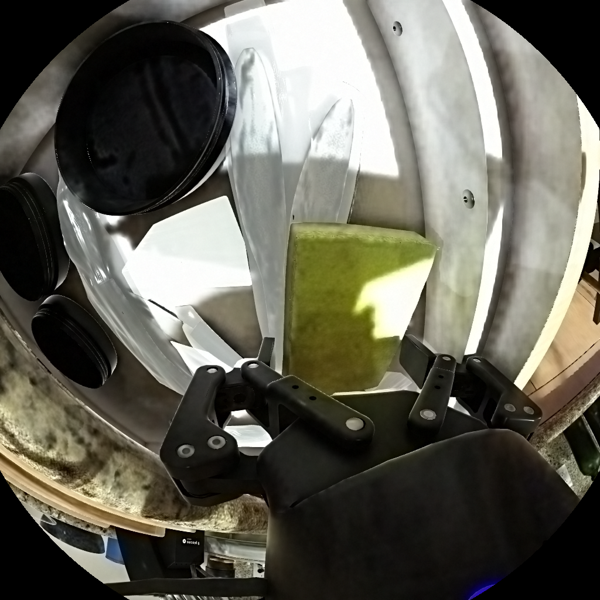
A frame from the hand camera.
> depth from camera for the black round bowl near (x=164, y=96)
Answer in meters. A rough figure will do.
0.07 meters.
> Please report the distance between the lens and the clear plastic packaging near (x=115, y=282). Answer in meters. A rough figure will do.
0.12 meters.
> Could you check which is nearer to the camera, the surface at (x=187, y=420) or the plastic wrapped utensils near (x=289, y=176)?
The surface at (x=187, y=420).
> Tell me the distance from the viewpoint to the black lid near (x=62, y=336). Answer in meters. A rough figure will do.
0.15 meters.
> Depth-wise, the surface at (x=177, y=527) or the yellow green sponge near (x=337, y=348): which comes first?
The yellow green sponge near (x=337, y=348).
